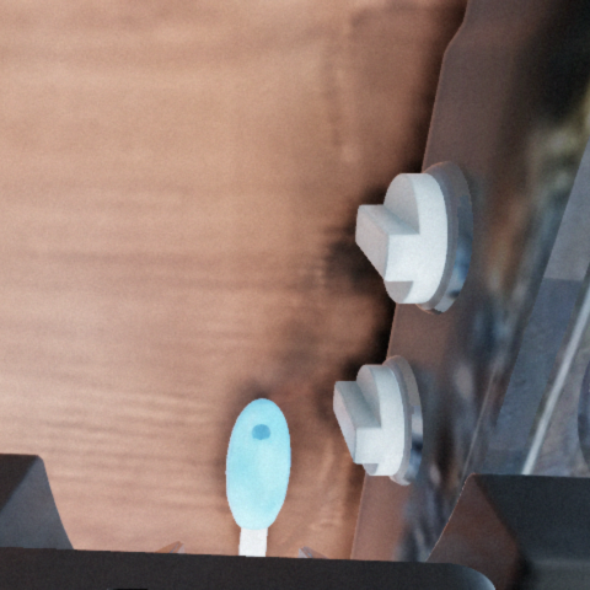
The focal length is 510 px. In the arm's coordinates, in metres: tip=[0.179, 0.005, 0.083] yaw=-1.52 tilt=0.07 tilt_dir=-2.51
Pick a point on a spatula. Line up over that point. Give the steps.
Spatula: pixel (262, 484)
Going straight down, the gripper lands at: (240, 520)
Error right in the image ≈ 0.006 m
Error up in the image ≈ 0.019 m
Image right, in the arm's axes = (cos(yaw), sin(yaw)) = (cos(-1.52), sin(-1.52)) = (0.051, -0.999)
Image up, in the arm's axes = (-sin(yaw), cos(yaw)) = (0.999, 0.051)
Move = error right * image right + error up * image up = 0.006 * (0.051, -0.999) + 0.019 * (0.999, 0.051) = (0.019, -0.005) m
Target = tip + move = (0.179, 0.005) + (0.019, -0.005) = (0.198, 0.000) m
Distance to move = sqrt(0.019^2 + (-0.005)^2) = 0.01965 m
Lined up to begin with (within 0.02 m)? 0.01965 < 0.02, so yes
